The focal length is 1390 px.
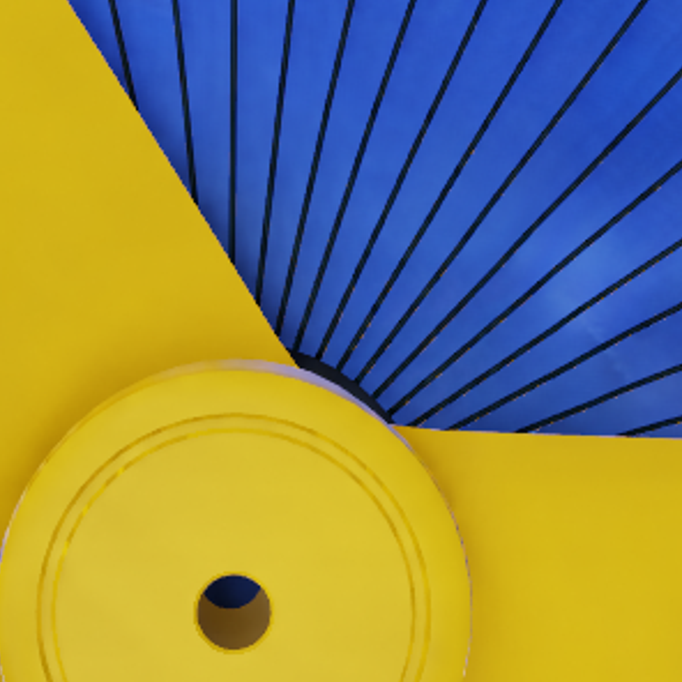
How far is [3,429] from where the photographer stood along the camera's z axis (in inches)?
6.19

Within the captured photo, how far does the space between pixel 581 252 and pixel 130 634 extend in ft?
0.277

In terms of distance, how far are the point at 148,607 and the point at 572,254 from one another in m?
0.080

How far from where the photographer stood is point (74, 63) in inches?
6.71

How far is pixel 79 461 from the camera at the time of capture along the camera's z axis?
0.150 metres

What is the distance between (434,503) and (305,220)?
0.173ft

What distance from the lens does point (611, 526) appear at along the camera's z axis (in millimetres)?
168

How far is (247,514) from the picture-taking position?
5.99 inches

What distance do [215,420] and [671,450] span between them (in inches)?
2.10

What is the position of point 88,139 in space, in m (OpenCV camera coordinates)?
(-0.031, -0.025, 0.169)

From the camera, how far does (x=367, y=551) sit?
0.503ft

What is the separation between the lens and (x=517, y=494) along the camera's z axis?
164mm

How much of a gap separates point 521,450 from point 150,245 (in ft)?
0.165

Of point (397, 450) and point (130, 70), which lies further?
point (130, 70)

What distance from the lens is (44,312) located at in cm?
16.2

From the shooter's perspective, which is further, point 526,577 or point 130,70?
point 130,70

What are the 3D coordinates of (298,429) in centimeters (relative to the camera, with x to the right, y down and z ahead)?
(-0.5, 1.0, 15.3)

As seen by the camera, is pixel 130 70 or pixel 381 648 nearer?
pixel 381 648

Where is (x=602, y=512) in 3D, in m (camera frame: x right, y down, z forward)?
(0.030, 0.020, 0.167)

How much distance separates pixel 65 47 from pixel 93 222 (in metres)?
0.023

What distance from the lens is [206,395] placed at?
0.497ft
